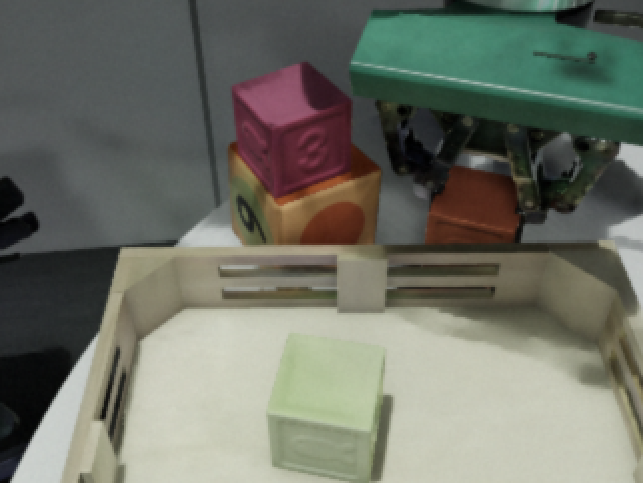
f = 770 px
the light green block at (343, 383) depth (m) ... 0.397
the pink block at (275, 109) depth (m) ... 0.443
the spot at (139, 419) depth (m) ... 0.442
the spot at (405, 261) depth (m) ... 0.476
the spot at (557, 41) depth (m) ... 0.348
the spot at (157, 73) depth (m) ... 1.351
